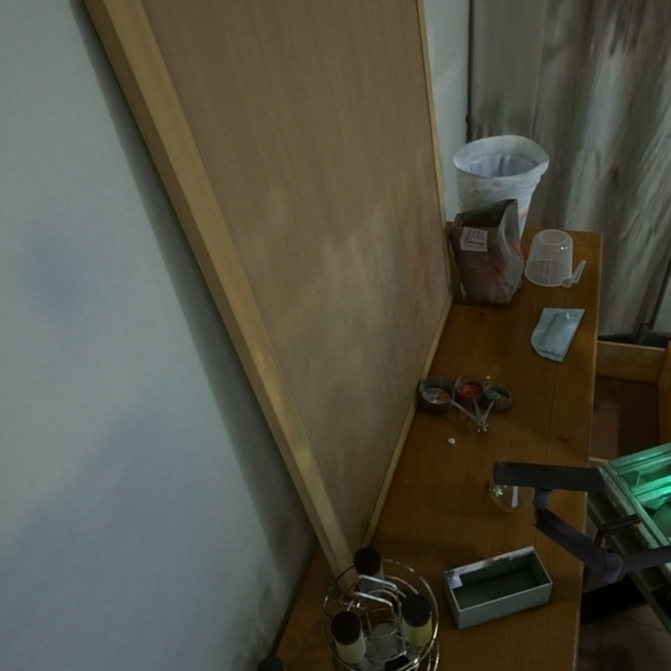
<question>Can you tell how far the open box at <485, 601> is from the camera? No need to be exact.</question>
<answer>106 cm.</answer>
<question>Estimate the distance from the camera to the point at <290, 583>. No need to be exact.</question>
<answer>112 cm.</answer>
<question>How far into the scene is the clear plastic measuring jug at <554, 272>, counting from the camera? No need to be exact.</question>
<answer>166 cm.</answer>
